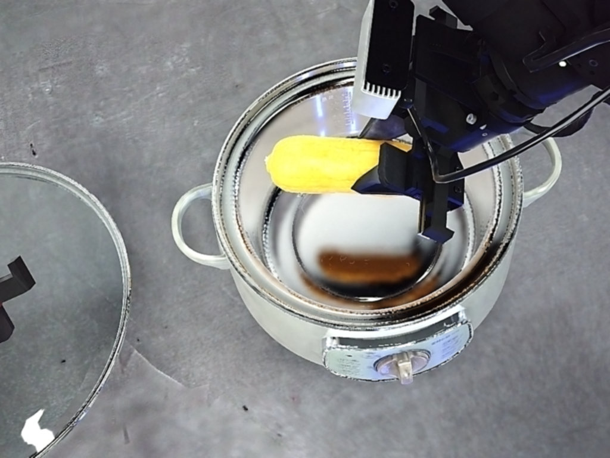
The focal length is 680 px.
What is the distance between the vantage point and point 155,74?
76.5cm

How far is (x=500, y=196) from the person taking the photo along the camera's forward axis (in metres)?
0.514

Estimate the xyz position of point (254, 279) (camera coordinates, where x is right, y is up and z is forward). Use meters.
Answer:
(-0.037, -0.038, 0.506)

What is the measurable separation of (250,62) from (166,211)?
0.647 feet

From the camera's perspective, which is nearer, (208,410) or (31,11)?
(208,410)

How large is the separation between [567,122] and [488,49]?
9.2 centimetres

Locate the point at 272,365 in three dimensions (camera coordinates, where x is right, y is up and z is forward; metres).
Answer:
(-0.029, -0.121, 0.607)

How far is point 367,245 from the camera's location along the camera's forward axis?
1.944 ft

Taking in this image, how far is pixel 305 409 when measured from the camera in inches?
23.12

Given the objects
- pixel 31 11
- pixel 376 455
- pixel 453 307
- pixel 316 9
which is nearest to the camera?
pixel 453 307

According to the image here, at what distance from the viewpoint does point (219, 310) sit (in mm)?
635

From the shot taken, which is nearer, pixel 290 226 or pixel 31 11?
pixel 290 226

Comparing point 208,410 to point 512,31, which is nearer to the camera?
point 512,31

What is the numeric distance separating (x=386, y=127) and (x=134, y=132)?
1.121ft

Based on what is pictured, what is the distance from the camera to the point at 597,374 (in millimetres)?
573

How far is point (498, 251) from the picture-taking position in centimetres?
49.3

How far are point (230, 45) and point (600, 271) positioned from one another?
0.453 meters

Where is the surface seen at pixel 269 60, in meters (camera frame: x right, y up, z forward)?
(-0.039, 0.186, 0.756)

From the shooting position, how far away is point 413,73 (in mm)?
358

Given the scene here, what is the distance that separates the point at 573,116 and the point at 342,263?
0.316 meters

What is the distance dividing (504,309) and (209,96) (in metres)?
0.379

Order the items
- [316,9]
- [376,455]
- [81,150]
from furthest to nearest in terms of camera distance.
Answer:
1. [316,9]
2. [81,150]
3. [376,455]

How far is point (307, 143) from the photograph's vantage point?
49.6 centimetres
